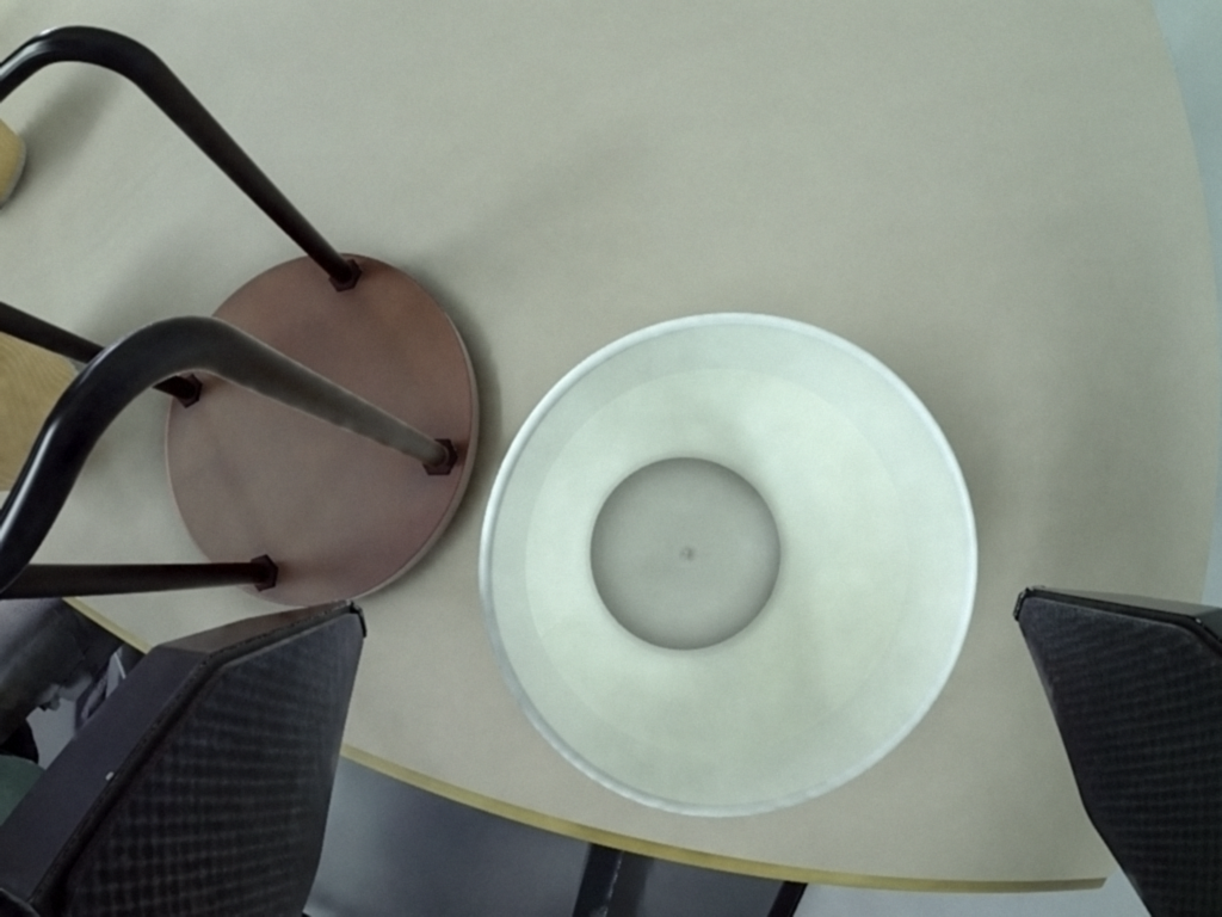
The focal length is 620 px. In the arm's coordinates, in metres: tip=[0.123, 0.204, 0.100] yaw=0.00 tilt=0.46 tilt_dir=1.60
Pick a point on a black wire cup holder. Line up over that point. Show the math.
Black wire cup holder: at (284, 488)
Spot straight below the gripper: (660, 585)
Gap right in the image: about -0.105 m
Gap up in the image: about 0.024 m
Image right, in the arm's axes = (cos(yaw), sin(yaw)) = (cos(0.00), sin(0.00)) = (1.000, 0.000)
Image up, in the arm's axes = (-sin(yaw), cos(yaw)) = (0.000, 1.000)
Move = gap right * image right + gap up * image up = -0.105 * (1.000, 0.000) + 0.024 * (0.000, 1.000) = (-0.105, 0.024) m
Goal = tip + move = (0.123, 0.204) + (-0.105, 0.024) = (0.018, 0.228) m
Distance to move = sqrt((-0.105)^2 + 0.024^2) = 0.108 m
Lined up to begin with (within 0.02 m)? 0.108 >= 0.02, so no
